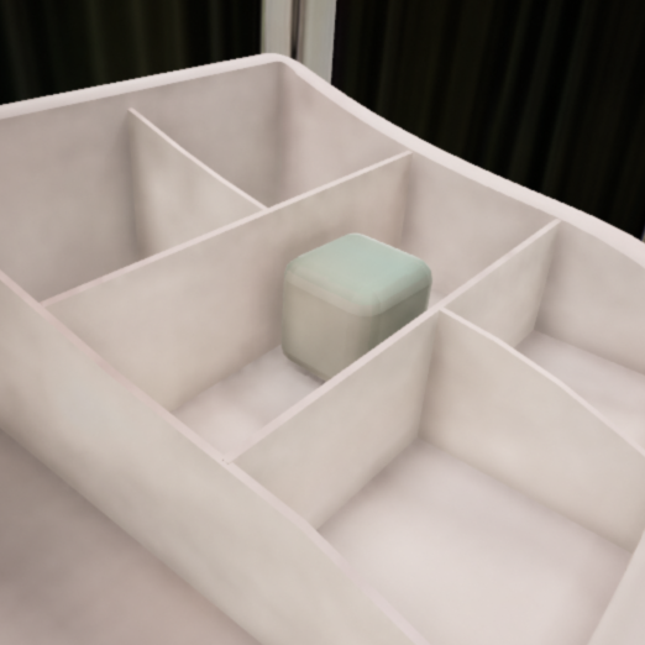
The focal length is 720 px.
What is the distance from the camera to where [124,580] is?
12.1cm

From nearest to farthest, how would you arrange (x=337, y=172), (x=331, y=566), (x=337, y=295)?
(x=331, y=566) → (x=337, y=295) → (x=337, y=172)

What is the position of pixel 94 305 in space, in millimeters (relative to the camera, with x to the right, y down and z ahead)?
(-41, -3, 129)

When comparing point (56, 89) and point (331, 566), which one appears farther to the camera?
point (56, 89)

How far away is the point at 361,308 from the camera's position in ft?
0.498

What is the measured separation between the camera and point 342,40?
27.87 inches

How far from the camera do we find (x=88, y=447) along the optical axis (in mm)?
126

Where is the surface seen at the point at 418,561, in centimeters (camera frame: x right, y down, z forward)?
(1.7, 4.2, 12.9)

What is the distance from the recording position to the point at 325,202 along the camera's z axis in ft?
0.572

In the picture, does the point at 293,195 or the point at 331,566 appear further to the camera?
the point at 293,195

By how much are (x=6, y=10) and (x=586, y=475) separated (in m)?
0.557

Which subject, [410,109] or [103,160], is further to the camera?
[410,109]

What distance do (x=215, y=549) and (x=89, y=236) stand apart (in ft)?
0.327

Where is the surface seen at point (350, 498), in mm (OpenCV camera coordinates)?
(5, 34, 140)

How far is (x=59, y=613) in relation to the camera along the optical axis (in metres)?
0.115

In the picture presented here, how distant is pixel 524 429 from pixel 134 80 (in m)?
0.125

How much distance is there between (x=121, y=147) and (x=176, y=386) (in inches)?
2.53

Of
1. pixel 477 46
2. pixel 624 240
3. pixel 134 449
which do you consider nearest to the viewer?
pixel 134 449

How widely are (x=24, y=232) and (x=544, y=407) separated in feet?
0.394

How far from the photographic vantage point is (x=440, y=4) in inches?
27.81

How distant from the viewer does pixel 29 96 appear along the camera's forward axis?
572 millimetres

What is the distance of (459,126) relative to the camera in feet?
2.559

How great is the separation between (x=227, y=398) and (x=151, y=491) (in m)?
0.048
